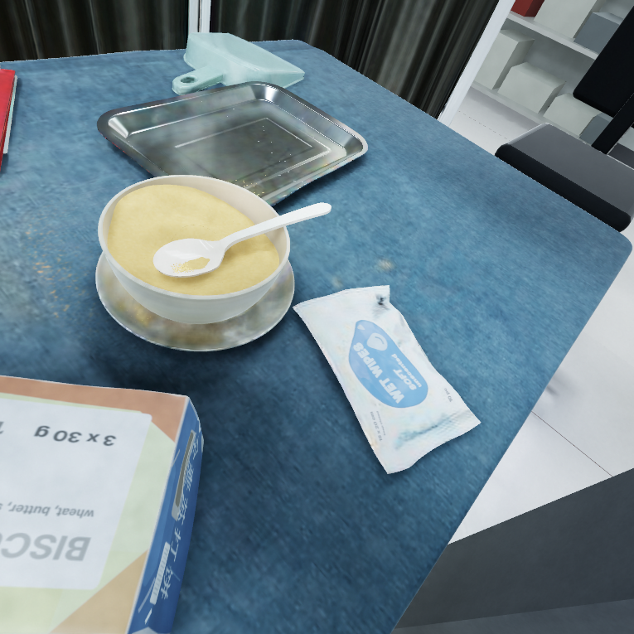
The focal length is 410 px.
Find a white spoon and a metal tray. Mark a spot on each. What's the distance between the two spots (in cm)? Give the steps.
White spoon: at (170, 257), depth ≈ 26.1 cm
Metal tray: at (254, 116), depth ≈ 49.0 cm
Offset in the image plane ≈ 20.4 cm
Depth offset = 49.0 - 26.1 = 22.9 cm
Straight-line distance = sqrt(offset in the image plane^2 + depth offset^2) = sqrt(20.4^2 + 22.9^2) = 30.7 cm
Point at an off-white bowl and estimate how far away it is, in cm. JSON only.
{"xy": [225, 191], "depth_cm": 30.3}
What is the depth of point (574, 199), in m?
1.207
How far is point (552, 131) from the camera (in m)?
1.460
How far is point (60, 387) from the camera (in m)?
0.194
